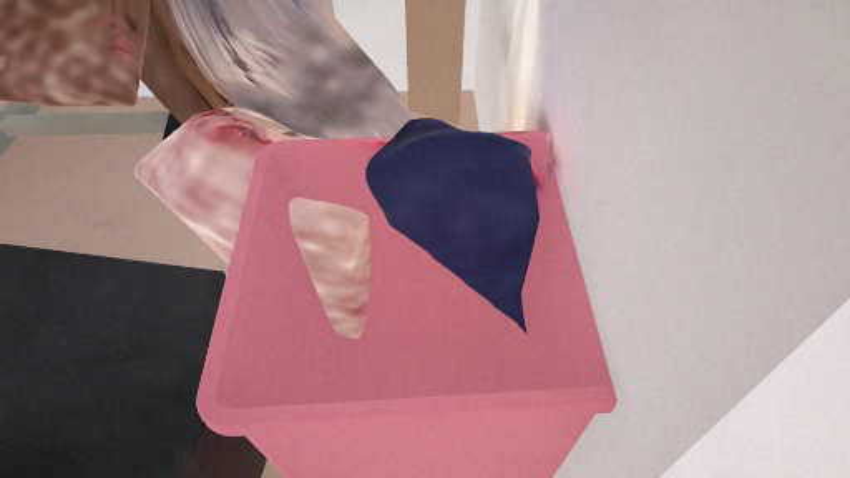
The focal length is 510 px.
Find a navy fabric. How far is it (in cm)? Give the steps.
Location: (464, 195)
Opposite edges: (436, 261), (527, 148)
Size in pixels = sqrt((527 - 436)^2 + (261 - 148)^2) = 145 px
True size ≈ 15.0 cm
Depth = focal length * true size / size in pixels = 510 * 15.0 / 145 = 52.8 cm
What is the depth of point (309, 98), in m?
0.644
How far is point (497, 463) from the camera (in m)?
0.505
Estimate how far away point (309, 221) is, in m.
0.613
